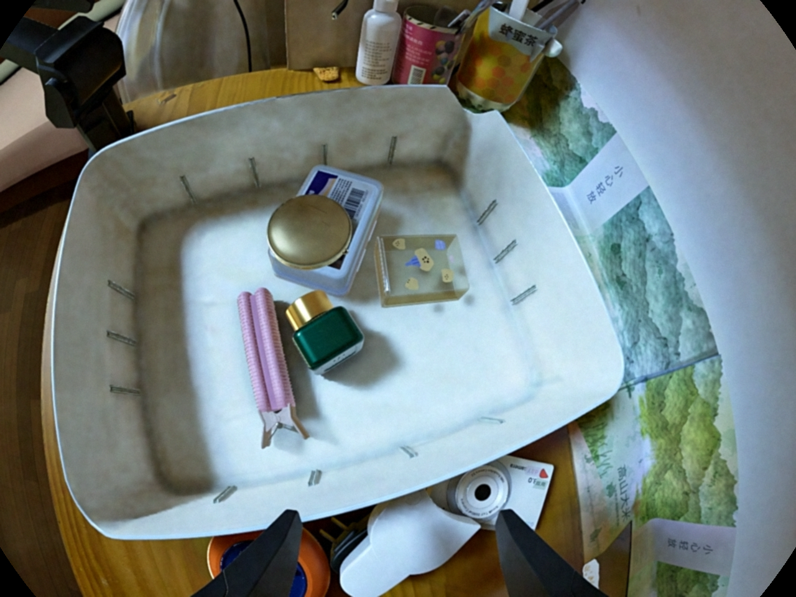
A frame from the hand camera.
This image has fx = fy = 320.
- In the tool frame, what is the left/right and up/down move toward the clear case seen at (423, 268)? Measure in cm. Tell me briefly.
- Approximately 1.8 centimeters right and 5.9 centimeters up.
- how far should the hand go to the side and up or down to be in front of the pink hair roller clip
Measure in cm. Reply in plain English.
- 8.0 centimeters left and 0.2 centimeters up to line up with the pink hair roller clip.
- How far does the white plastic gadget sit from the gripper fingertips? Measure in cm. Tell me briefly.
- My estimate: 9.2 centimeters.
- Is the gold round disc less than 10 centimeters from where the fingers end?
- No
